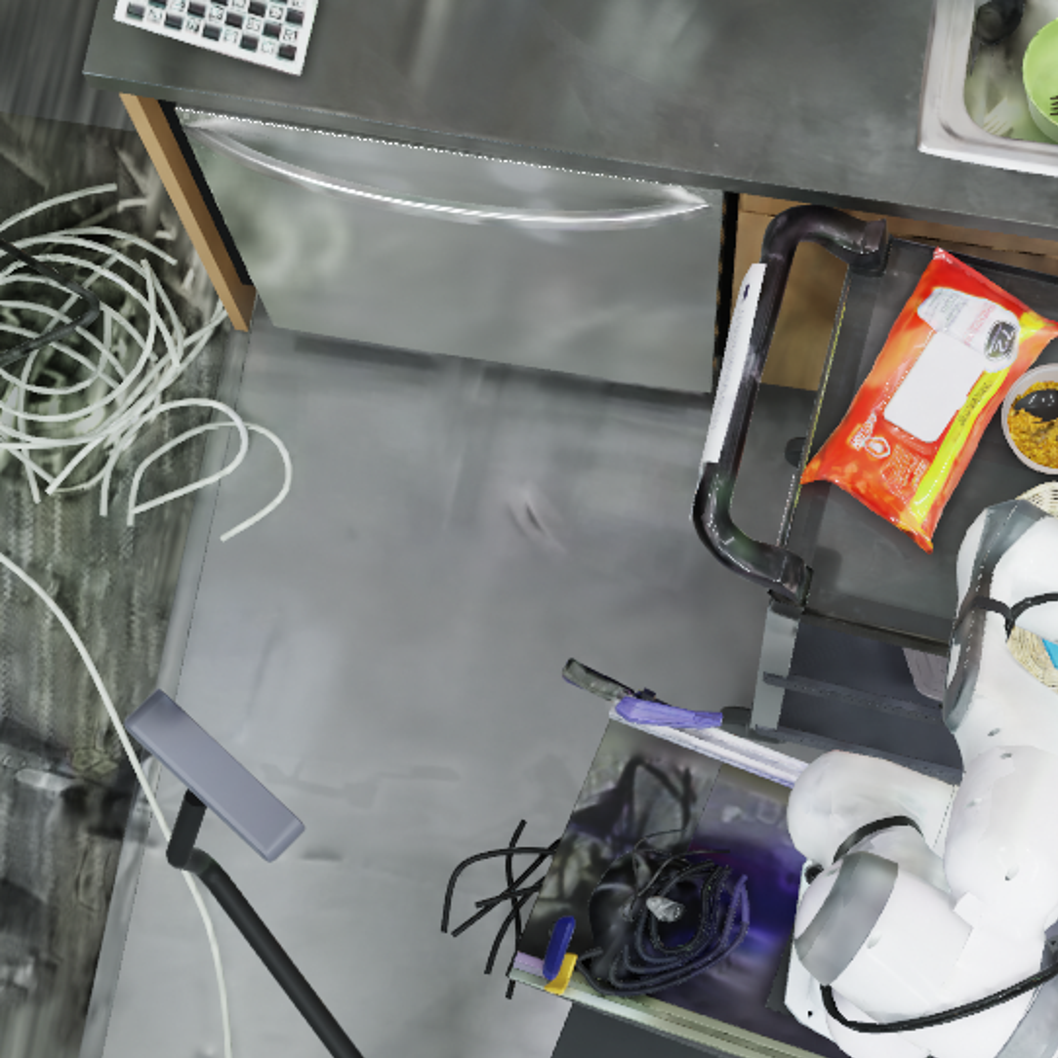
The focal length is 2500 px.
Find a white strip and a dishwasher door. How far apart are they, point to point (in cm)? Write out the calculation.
White strip: pixel (738, 338), depth ≈ 250.9 cm
Dishwasher door: pixel (383, 244), depth ≈ 296.8 cm
Offset across the image ≈ 44.9 cm
Depth offset = 296.8 - 250.9 = 45.9 cm
Total distance = sqrt(offset across the image^2 + depth offset^2) = sqrt(44.9^2 + 45.9^2) = 64.2 cm
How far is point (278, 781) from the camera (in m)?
3.327
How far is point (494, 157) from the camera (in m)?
2.671
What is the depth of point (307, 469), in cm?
343.3
